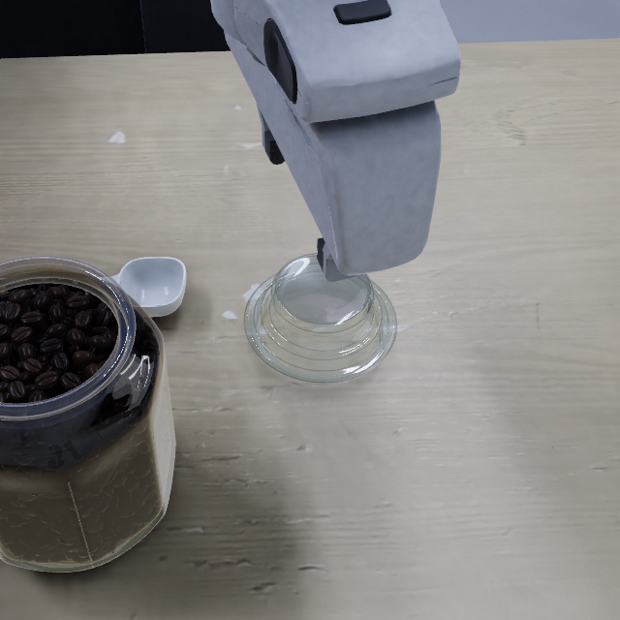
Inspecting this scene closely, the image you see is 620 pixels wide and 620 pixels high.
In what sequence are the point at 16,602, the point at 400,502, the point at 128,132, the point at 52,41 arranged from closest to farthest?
1. the point at 16,602
2. the point at 400,502
3. the point at 128,132
4. the point at 52,41

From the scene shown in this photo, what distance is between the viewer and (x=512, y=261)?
680 mm

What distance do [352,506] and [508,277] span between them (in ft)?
0.684

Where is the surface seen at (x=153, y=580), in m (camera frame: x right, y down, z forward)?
(-0.083, 0.143, 0.520)

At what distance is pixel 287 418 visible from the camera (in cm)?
58.9

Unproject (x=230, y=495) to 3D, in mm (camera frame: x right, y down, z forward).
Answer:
(-45, 104, 554)

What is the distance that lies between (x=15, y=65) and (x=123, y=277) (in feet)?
0.882

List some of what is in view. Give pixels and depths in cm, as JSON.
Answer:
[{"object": "glass jar lid", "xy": [306, 310], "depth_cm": 58.7}]

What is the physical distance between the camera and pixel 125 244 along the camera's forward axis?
676mm

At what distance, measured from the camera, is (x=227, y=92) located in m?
0.788

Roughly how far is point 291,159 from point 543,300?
27.0 centimetres

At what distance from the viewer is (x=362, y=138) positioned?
14.89 inches

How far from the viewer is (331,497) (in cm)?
55.6

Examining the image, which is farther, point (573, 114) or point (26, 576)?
point (573, 114)

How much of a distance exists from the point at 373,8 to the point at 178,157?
0.386 metres

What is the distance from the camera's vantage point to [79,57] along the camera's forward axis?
0.810 metres

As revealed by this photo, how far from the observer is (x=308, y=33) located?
364 millimetres

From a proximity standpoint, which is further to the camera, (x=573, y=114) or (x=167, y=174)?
(x=573, y=114)
